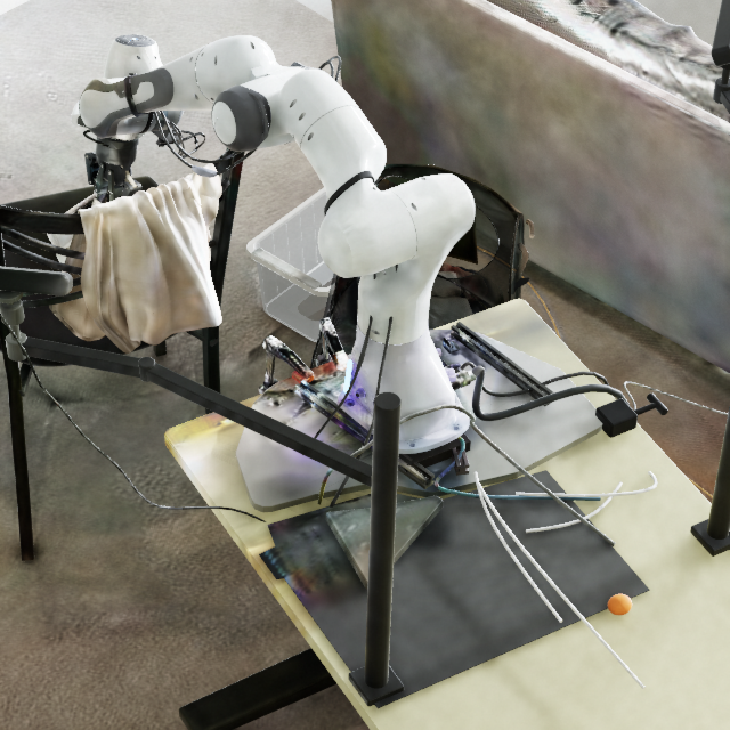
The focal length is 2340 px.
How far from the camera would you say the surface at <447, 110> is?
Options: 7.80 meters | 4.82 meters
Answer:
4.82 meters
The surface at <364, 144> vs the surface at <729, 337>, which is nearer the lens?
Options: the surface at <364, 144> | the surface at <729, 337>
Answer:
the surface at <364, 144>
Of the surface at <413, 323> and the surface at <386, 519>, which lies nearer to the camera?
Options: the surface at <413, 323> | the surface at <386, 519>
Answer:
the surface at <386, 519>
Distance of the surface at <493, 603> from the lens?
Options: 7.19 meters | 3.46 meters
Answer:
3.46 meters
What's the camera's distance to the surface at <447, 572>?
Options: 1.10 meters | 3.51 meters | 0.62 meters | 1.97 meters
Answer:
3.51 meters
